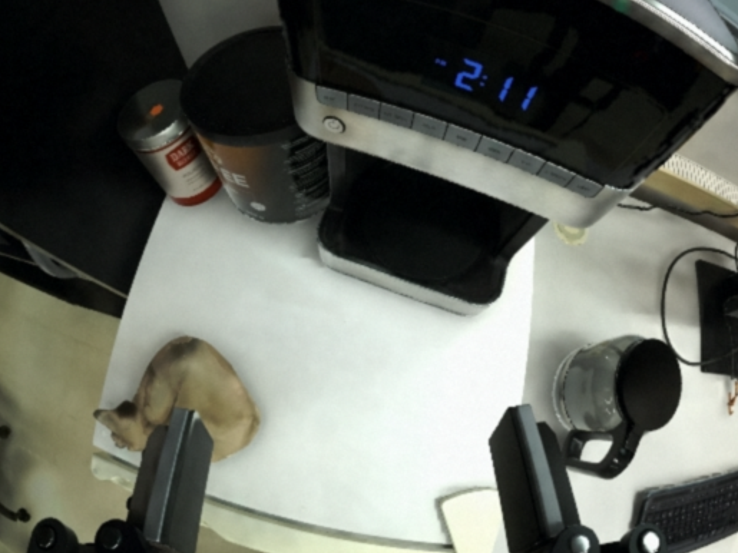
If I'm looking through this camera, how far away is the coffee machine seen at (576, 105)? -> I'd estimate 121 mm.
Work out how far the black keyboard seen at (700, 516) is from the camera's viewpoint. -> Maybe 416 mm.
Looking at this photo, is the spot at (648, 520) farther from the camera than the spot at (227, 364)? Write 1 for yes and 0 for no. -> 1
